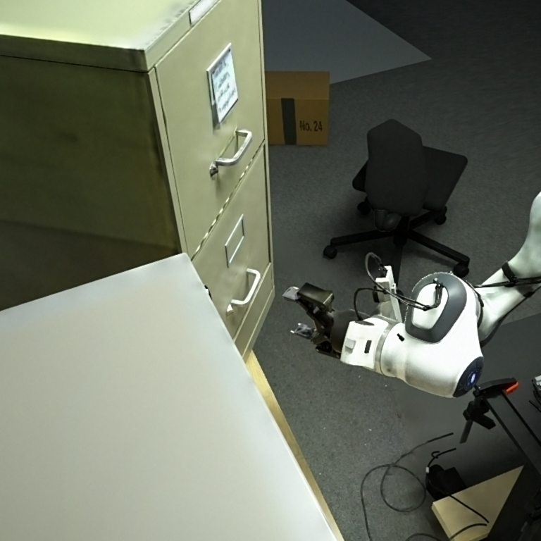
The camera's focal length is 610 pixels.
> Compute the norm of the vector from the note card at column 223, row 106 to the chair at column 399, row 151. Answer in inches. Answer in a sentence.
The actual distance between the note card at column 223, row 106 and the chair at column 399, row 151 is close to 60.0 inches.
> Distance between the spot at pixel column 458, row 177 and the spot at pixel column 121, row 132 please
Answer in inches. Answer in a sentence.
The distance separating the spot at pixel column 458, row 177 and the spot at pixel column 121, row 132 is roughly 80.2 inches.
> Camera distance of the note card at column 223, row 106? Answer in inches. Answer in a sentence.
The estimated depth of the note card at column 223, row 106 from the camera is 34.7 inches.
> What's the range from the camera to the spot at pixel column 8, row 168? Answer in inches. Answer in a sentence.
The depth of the spot at pixel column 8, row 168 is 33.5 inches.
